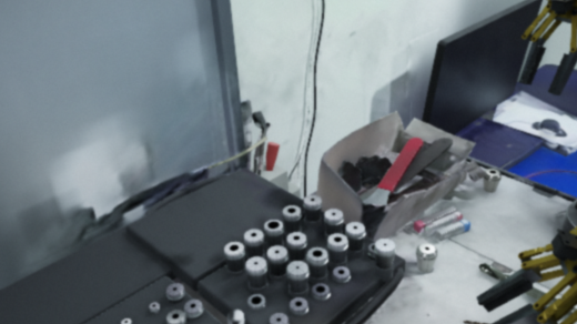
Comparing the point at 539,166 with the tray collet at 295,252, the object at greater depth is the point at 539,166.
Measured from the camera, the farther of the monitor at 457,87 and the point at 132,312 is the monitor at 457,87.
Depth-wise, the point at 559,180 exceeds the point at 260,150 by 45.4 centimetres.
The z-distance from the camera to the point at 376,209 is 80.5 centimetres.
Of the pair the point at 176,314 and the point at 180,209, the one farther out is the point at 180,209.
The photo places the red handled spanner wrench at 406,159 at a depth of 98.1 centimetres.
The red handled spanner wrench at 406,159 and the tray collet at 295,252 sit about 33.2 centimetres from each other.
